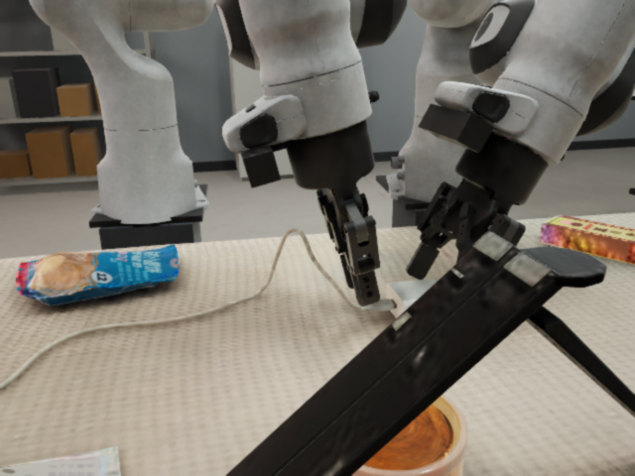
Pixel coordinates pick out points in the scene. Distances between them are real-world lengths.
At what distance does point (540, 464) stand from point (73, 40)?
76.8 centimetres

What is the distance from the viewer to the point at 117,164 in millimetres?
837

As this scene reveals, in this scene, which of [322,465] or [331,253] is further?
[331,253]

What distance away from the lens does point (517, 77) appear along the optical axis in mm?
493

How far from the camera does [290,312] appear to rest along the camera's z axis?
573mm

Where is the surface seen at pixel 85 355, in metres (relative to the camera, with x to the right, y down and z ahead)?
(-0.210, 0.107, 0.501)

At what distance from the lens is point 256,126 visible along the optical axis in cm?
44.9

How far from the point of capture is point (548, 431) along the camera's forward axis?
0.396m

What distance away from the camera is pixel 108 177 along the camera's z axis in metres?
0.855

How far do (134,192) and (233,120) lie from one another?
16.74 inches

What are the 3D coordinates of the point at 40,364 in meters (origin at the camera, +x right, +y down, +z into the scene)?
(-0.245, 0.112, 0.488)

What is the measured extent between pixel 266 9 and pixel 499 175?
248mm

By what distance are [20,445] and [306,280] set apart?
0.340 meters

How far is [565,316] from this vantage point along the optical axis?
556mm

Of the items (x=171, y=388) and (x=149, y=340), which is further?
(x=149, y=340)

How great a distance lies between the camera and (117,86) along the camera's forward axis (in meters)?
0.793

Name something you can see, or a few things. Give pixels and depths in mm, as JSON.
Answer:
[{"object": "black folding stand", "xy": [506, 276], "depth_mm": 255}, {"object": "white cable", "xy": [345, 297], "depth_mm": 543}, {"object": "blue snack bag", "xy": [104, 275], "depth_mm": 599}]
